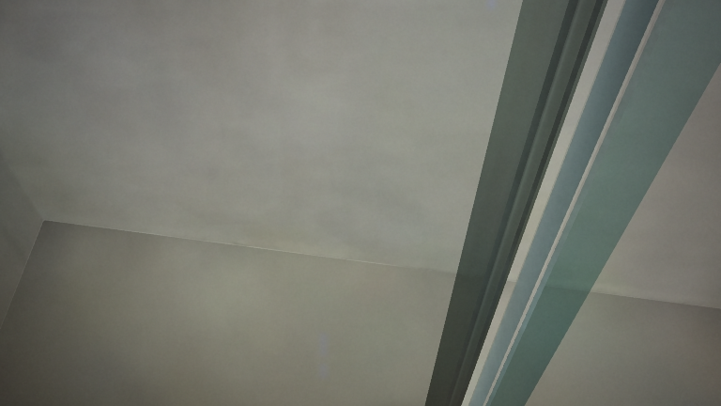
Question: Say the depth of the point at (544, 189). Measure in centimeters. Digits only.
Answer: 132.6

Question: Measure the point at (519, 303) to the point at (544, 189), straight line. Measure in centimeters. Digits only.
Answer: 124.6

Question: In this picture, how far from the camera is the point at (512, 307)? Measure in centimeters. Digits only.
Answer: 11.8

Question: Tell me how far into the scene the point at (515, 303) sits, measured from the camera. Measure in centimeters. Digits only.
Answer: 11.4

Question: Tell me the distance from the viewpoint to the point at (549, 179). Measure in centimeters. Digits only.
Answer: 130.0

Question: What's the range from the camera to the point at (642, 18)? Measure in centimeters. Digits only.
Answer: 6.4

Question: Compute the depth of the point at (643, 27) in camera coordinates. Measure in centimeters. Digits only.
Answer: 6.3

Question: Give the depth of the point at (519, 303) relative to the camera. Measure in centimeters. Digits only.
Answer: 11.1

